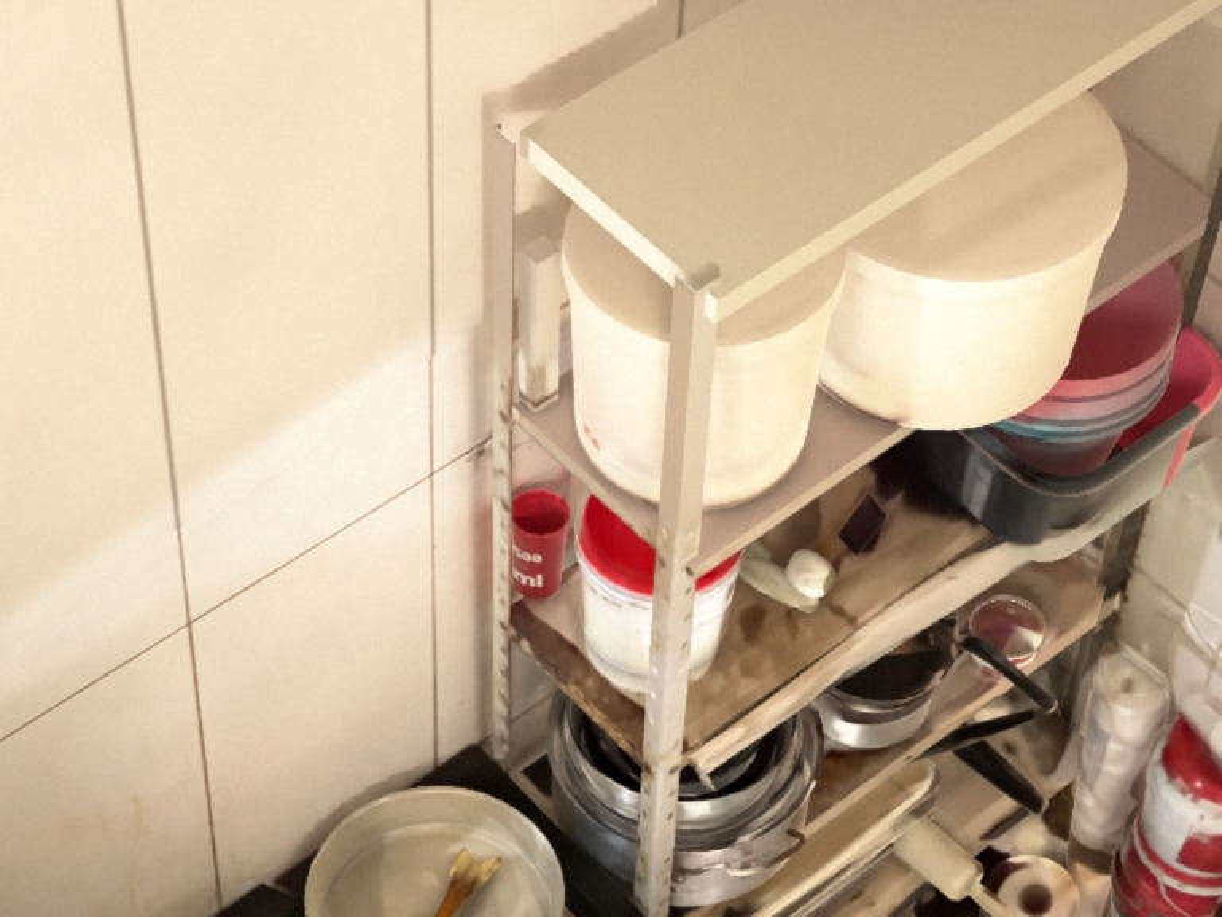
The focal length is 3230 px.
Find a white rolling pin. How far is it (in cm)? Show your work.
Pixel: (952, 858)
Edges: (941, 891), (971, 856)
Apparent span = √((971 − 941)² + (891 − 856)²) = 46 px
Physical span ≈ 6.1 cm
Depth = focal length × physical span / apparent span = 3230 × 6.1 / 46 = 428.3 cm
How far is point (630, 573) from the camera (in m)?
3.556
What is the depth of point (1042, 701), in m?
3.894
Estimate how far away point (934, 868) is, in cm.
428.5
